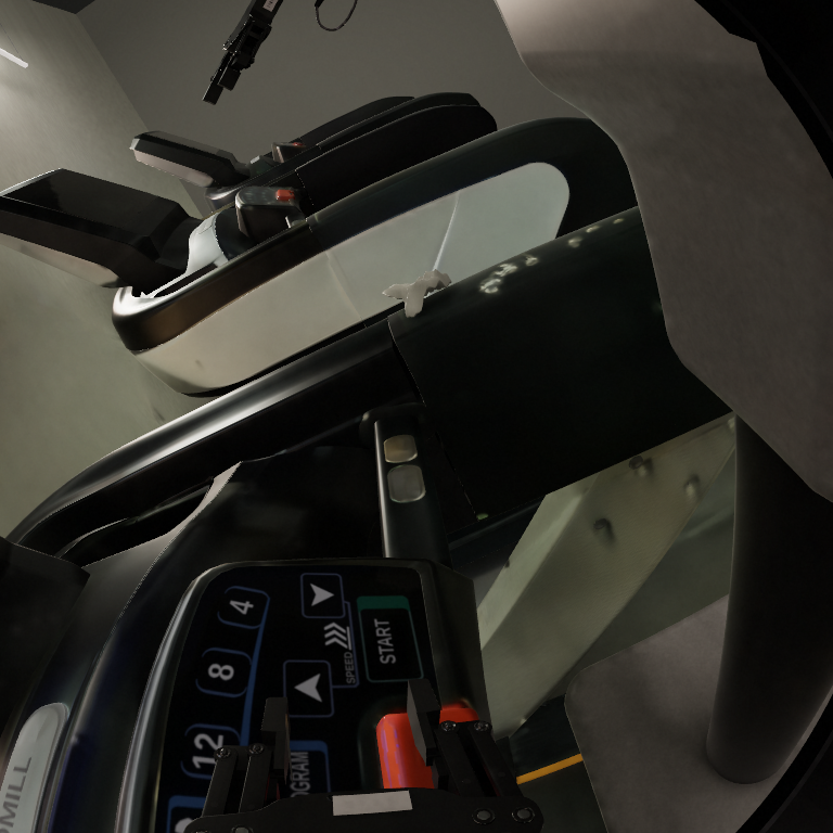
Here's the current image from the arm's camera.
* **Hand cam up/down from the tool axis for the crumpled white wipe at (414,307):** Up.
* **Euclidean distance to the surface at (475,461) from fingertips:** 395 mm.
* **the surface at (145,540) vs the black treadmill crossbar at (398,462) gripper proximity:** The black treadmill crossbar at (398,462).
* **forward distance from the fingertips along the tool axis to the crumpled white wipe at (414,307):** 346 mm.
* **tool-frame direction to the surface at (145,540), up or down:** Down.
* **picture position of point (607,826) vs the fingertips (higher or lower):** Lower.
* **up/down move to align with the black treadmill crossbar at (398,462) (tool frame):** Up 29 mm.
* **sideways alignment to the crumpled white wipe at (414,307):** Right 81 mm.
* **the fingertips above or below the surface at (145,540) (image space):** Below.
